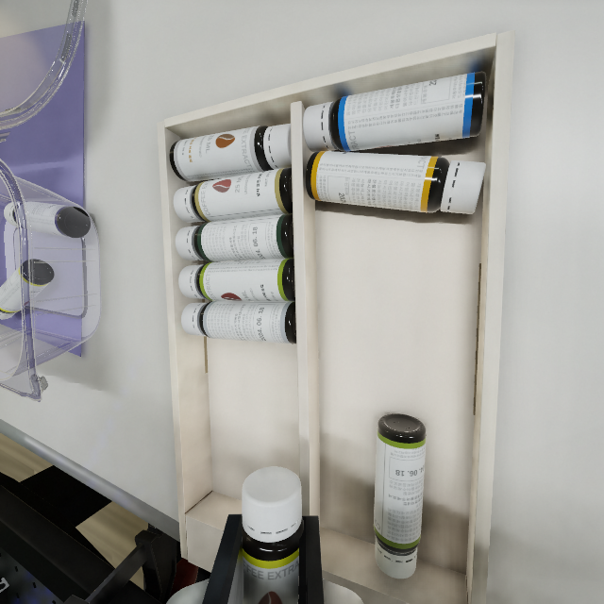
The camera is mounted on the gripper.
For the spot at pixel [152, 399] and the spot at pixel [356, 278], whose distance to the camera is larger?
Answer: the spot at pixel [152, 399]
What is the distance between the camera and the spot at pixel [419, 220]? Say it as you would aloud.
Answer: seventeen centimetres
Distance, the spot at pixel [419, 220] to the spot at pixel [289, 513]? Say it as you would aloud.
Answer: fourteen centimetres
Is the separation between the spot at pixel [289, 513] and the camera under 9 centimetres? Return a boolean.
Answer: false
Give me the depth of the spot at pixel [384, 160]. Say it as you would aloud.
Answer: fifteen centimetres
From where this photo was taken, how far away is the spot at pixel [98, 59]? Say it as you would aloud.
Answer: twenty-five centimetres
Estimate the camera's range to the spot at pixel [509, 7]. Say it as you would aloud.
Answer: fourteen centimetres
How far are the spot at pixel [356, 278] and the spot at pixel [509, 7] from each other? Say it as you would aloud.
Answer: thirteen centimetres
